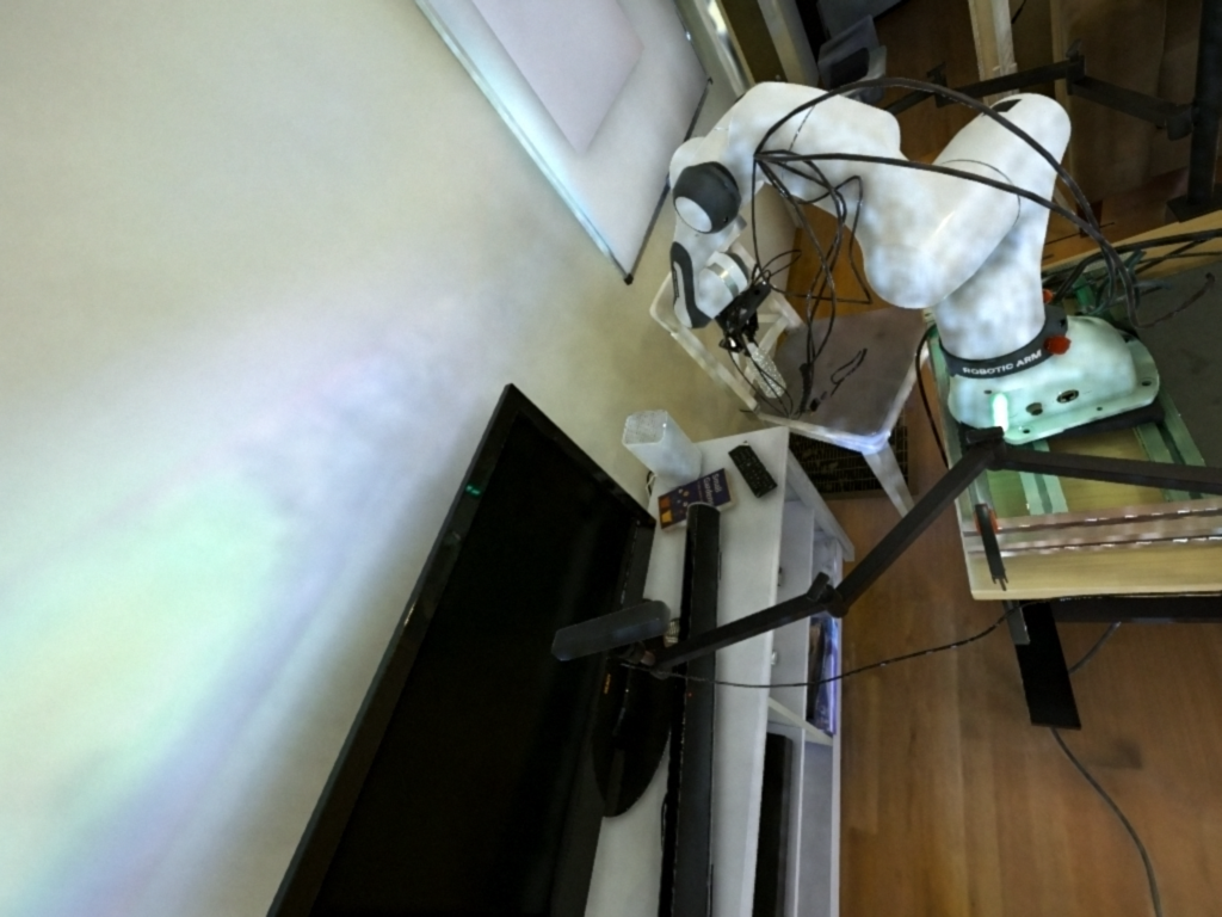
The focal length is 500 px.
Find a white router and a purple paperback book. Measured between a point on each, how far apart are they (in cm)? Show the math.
White router: at (659, 456), depth ~ 119.7 cm
Purple paperback book: at (718, 490), depth ~ 117.5 cm
Offset in the image plane ~ 16.0 cm
Depth offset = 119.7 - 117.5 = 2.2 cm
Distance = sqrt(offset in the image plane**2 + depth offset**2) = sqrt(16.0**2 + 2.2**2) = 16.2 cm
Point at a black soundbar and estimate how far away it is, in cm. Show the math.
Location: (691, 774)
Edge pixels: (666, 796), (712, 798)
Span in the image = sqrt((712 - 666)**2 + (798 - 796)**2) = 46 px
True span ~ 7.6 cm
Depth = focal length * true span / span in the image = 500 * 7.6 / 46 = 82.6 cm
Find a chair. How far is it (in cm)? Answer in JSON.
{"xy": [735, 388], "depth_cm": 147.0}
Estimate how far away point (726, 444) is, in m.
1.282
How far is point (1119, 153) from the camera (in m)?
1.479
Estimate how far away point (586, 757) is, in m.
0.883
